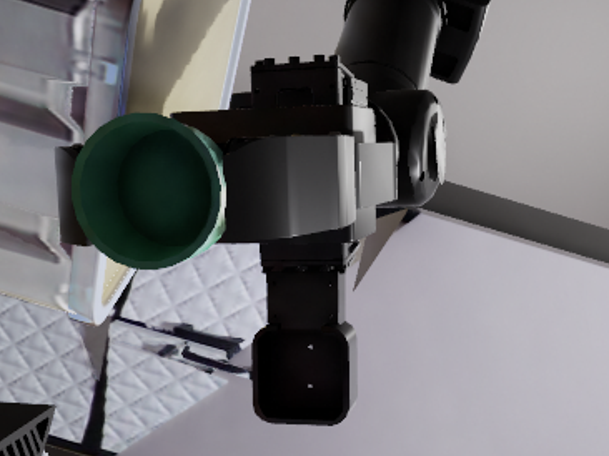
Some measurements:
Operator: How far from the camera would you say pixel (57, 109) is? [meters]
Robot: 0.475 m
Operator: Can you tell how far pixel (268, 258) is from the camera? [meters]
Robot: 0.383 m
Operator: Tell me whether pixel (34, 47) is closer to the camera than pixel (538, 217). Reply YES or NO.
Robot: YES
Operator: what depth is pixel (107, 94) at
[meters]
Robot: 0.457 m
